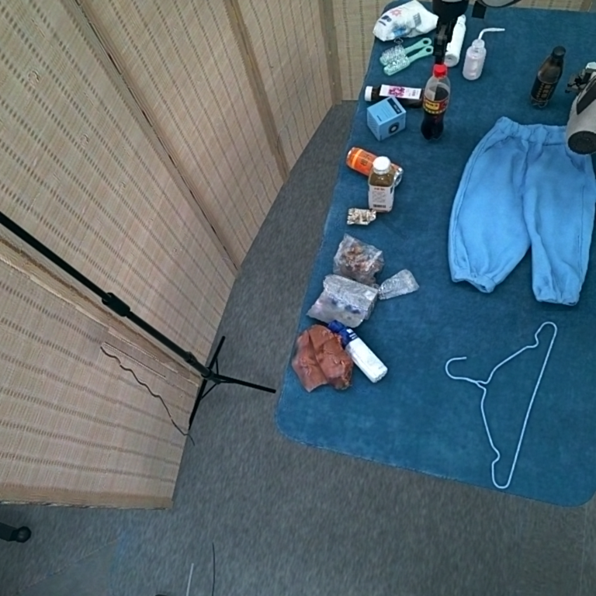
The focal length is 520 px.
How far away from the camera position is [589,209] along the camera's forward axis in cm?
129.6

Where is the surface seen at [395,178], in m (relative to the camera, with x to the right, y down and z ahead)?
(0.258, -0.316, 1.385)

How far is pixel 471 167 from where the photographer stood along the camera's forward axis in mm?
1386

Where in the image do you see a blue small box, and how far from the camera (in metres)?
[386,123], 1.434 metres

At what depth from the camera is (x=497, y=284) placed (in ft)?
4.203

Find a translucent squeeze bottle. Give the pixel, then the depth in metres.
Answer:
[477, 55], 1.445 metres

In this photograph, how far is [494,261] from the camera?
51.20 inches

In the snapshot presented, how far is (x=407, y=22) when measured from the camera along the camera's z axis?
1.567 m

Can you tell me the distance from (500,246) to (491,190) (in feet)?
0.523

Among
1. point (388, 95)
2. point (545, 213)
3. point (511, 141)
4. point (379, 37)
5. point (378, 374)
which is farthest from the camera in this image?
point (379, 37)

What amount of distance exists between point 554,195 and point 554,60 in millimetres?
335

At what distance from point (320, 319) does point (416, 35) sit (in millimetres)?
960

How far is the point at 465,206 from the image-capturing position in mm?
1366

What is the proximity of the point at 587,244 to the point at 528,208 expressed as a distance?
0.164 m

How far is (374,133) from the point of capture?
58.96 inches

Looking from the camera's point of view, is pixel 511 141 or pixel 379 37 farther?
pixel 379 37

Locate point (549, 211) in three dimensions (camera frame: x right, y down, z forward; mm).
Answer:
(627, -216, 1303)

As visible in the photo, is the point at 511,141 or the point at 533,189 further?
the point at 511,141

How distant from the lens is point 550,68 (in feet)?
4.357
